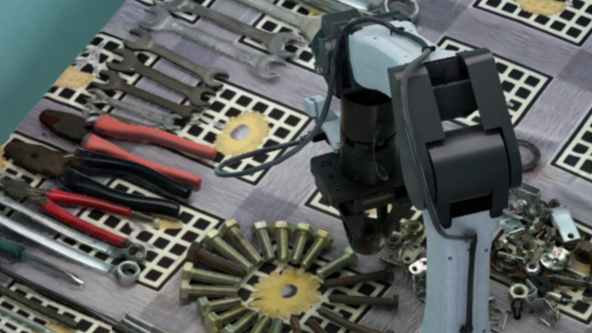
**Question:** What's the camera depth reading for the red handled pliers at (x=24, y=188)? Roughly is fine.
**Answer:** roughly 2.9 m

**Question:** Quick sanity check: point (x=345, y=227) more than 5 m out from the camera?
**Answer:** nope

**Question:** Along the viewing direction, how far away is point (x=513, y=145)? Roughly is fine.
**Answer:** roughly 2.4 m

